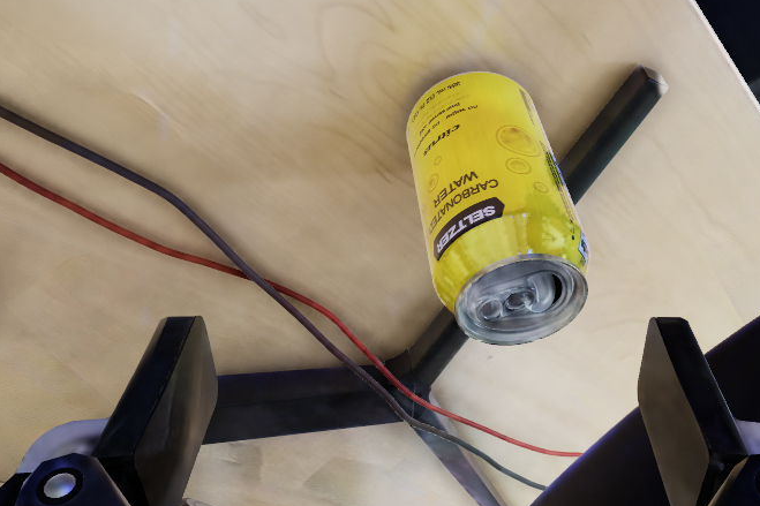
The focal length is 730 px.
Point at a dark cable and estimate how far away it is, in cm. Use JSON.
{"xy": [49, 136], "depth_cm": 34.1}
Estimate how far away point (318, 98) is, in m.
0.353
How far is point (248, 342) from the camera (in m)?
0.479
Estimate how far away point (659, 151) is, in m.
0.409
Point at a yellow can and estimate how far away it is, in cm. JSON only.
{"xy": [468, 121], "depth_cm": 31.9}
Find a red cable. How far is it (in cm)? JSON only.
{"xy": [4, 168], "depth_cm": 35.3}
